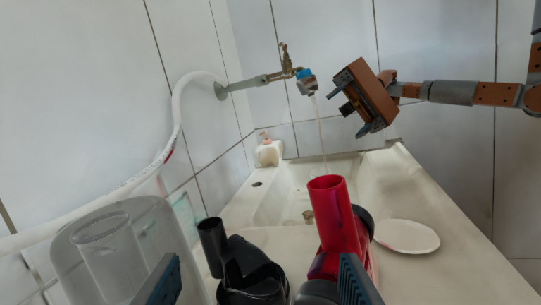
What does the cream soap bottle at 272,153 measure across? Answer in mm. Number only. -> 96
How much is the width of the tap filter at 306,87? Answer in mm. Number only. -> 42
Which is nearer in depth, the white hose at 42,230 or the cream soap bottle at 272,153? -> white hose
